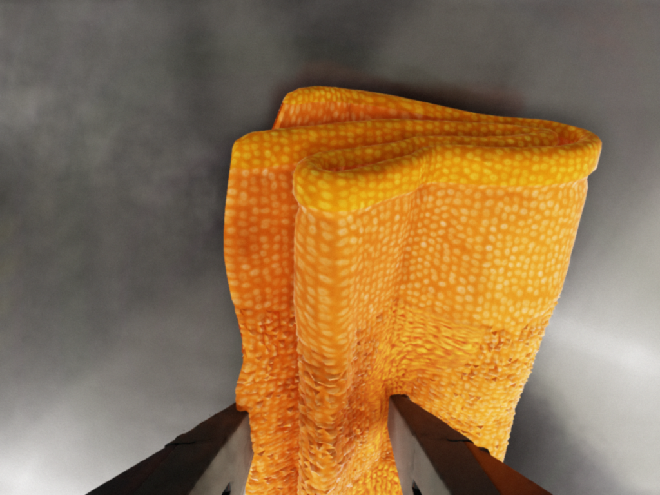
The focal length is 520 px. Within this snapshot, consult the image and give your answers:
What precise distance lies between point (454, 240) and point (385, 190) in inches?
0.94

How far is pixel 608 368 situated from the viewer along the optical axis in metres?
0.169

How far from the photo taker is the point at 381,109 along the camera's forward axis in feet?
0.386

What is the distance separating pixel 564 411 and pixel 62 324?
169 mm

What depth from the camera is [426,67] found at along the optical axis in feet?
0.424

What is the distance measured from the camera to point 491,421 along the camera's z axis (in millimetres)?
141

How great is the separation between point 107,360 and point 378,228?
0.381 feet

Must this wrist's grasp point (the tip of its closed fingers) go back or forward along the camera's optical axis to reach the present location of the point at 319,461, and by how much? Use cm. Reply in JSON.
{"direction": "back", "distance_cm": 1.8}

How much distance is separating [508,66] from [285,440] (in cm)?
11.3

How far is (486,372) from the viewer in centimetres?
12.8

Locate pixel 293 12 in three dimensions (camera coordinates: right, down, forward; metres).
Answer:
(-0.009, -0.056, 0.124)

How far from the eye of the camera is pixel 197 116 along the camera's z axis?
13.6 centimetres

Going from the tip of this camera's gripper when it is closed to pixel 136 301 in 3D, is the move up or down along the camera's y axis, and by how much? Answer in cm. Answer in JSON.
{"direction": "up", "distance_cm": 2.6}

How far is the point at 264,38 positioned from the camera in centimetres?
12.7

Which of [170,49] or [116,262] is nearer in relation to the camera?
[170,49]

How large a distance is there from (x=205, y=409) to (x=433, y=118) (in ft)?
0.408

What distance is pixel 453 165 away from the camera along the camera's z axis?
0.100m

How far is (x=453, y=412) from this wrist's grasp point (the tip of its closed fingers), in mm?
35

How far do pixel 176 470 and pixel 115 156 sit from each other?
0.084m

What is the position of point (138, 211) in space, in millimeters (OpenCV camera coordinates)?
(-54, -10, 148)

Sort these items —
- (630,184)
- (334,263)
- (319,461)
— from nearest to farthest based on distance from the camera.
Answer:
(334,263), (319,461), (630,184)

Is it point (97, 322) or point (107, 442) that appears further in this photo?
point (107, 442)

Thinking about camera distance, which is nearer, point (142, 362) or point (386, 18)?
point (386, 18)

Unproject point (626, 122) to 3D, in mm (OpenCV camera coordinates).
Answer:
(77, -32, 135)

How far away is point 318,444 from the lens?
117 millimetres

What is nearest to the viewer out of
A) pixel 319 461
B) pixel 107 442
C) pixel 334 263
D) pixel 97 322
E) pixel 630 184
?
pixel 334 263

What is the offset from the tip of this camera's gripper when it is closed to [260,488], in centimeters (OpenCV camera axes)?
(-1.8, 2.6, 0.9)
